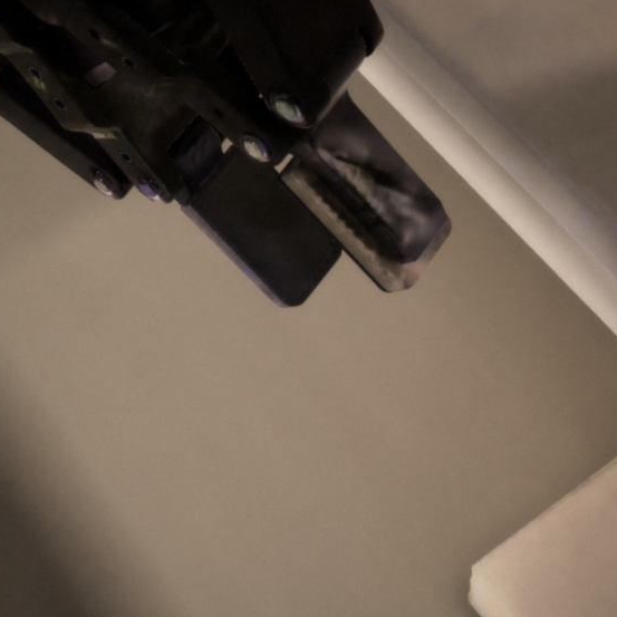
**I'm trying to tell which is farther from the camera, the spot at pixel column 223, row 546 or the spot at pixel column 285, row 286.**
spot at pixel column 223, row 546

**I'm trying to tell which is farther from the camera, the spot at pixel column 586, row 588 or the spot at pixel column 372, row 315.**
spot at pixel column 372, row 315

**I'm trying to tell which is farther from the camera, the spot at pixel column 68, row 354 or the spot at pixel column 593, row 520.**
spot at pixel column 68, row 354

